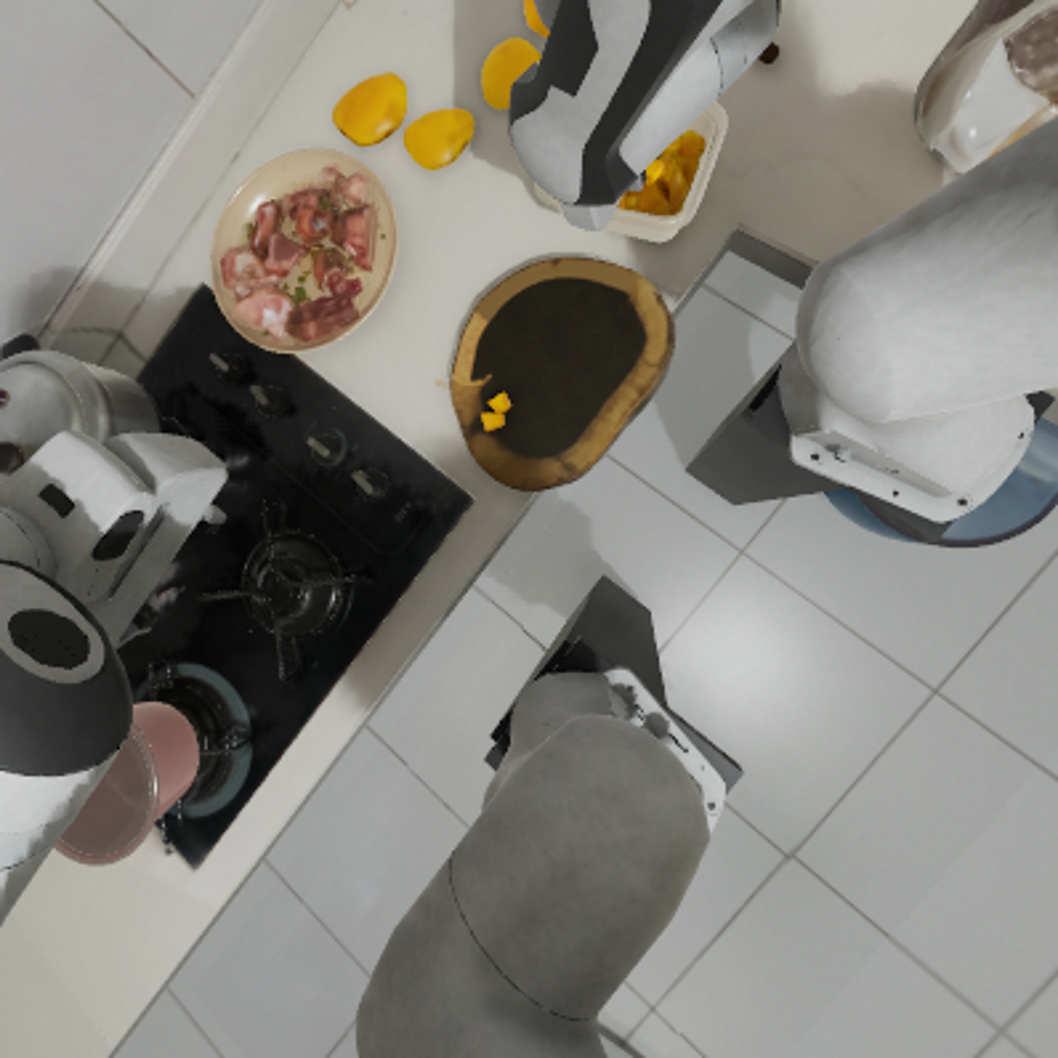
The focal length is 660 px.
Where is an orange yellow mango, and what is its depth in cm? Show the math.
Location: (384, 110)
Edges: (340, 132), (406, 88)
Span in the image = √((406 − 340)² + (132 − 88)²) = 79 px
Actual span ≈ 9.9 cm
Depth = focal length × actual span / span in the image = 660 × 9.9 / 79 = 82.7 cm
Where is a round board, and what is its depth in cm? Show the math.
Location: (583, 328)
Edges: (474, 459), (632, 270)
Span in the image = √((632 − 474)² + (459 − 270)²) = 246 px
Actual span ≈ 26.4 cm
Depth = focal length × actual span / span in the image = 660 × 26.4 / 246 = 70.8 cm
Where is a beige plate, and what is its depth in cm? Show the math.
Location: (312, 160)
Edges: (304, 149), (304, 352)
Span in the image = 352 − 149 = 203 px
Actual span ≈ 25.6 cm
Depth = focal length × actual span / span in the image = 660 × 25.6 / 203 = 83.2 cm
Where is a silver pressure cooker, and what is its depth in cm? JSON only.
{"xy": [97, 386], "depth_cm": 71.6}
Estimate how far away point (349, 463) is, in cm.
80.7
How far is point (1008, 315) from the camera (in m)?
0.282
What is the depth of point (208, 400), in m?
0.866
